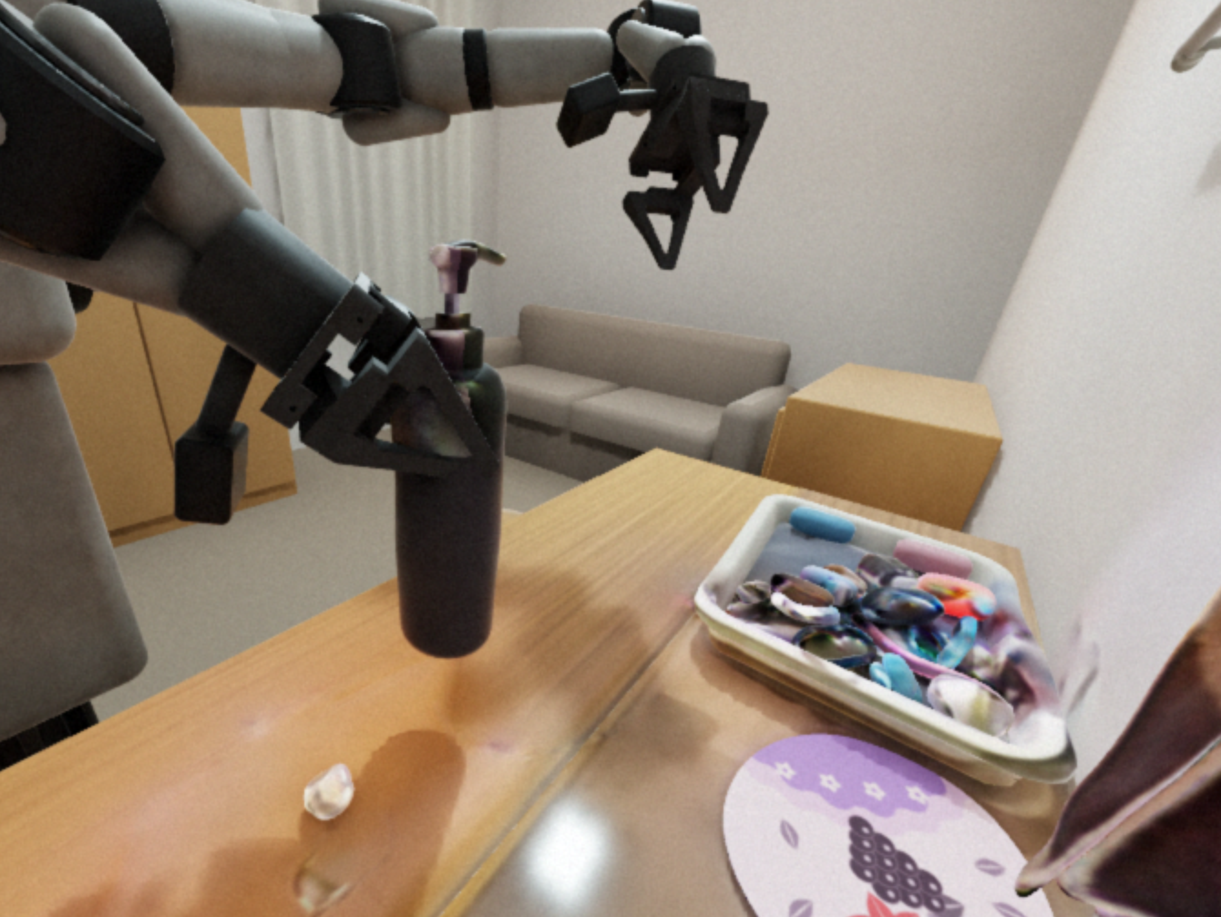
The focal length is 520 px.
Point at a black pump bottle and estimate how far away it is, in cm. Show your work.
Pixel: (440, 606)
Opposite edges: (448, 242), (448, 659)
Apparent size = 659 - 242 = 417 px
Real size ~ 22.5 cm
Depth = focal length * real size / apparent size = 520 * 22.5 / 417 = 28.1 cm
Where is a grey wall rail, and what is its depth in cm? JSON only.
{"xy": [1196, 48], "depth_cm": 54.8}
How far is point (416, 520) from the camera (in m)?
0.276
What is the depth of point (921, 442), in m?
1.170
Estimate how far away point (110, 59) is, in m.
0.164
